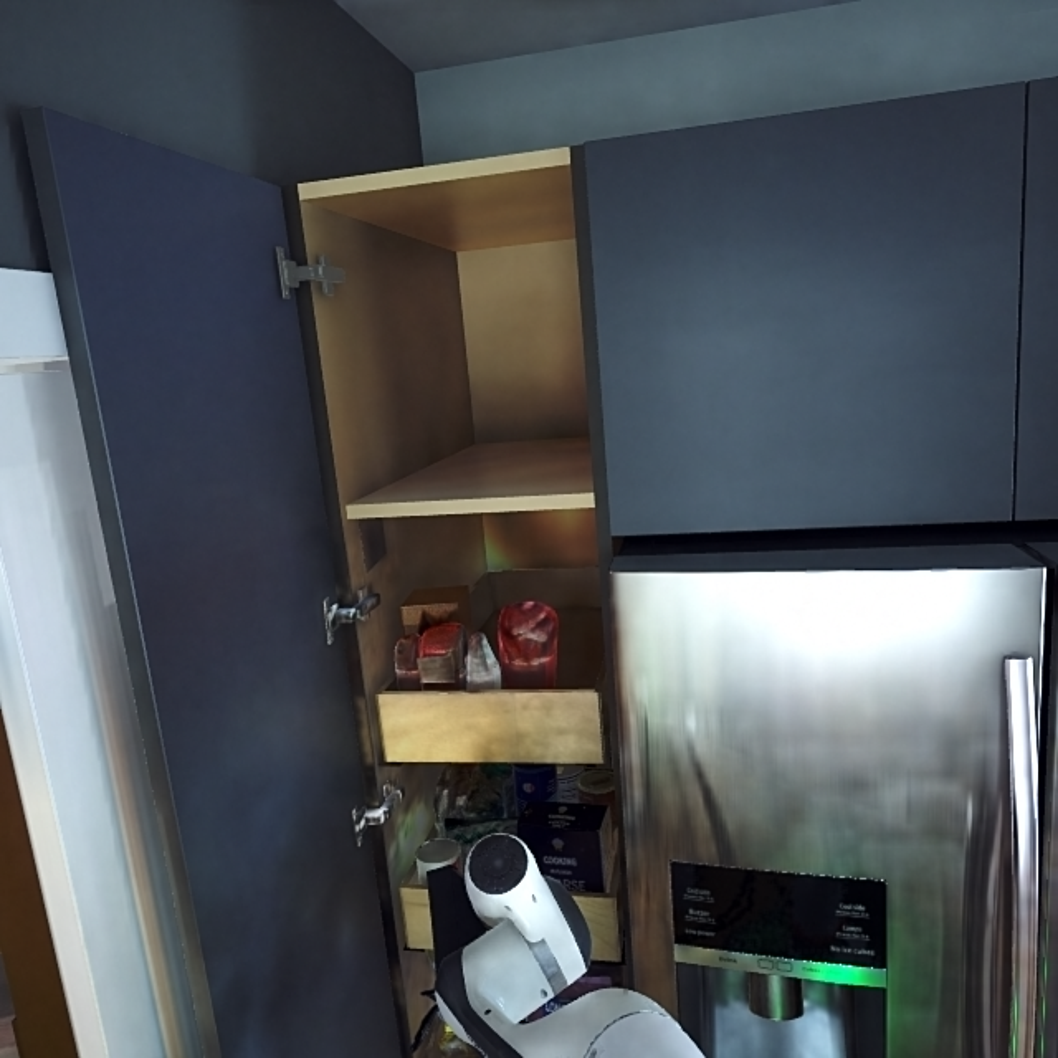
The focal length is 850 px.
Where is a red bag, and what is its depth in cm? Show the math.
Pixel: (536, 643)
Edge pixels: (499, 644), (557, 644)
Size in the image = 557 - 499 = 58 px
Physical size: about 8.5 cm
Depth = focal length * physical size / size in the image = 850 * 8.5 / 58 = 124.6 cm
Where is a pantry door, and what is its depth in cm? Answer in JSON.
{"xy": [288, 885], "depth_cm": 102.0}
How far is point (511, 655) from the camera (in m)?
1.248
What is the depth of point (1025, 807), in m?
0.869
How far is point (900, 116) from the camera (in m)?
0.906
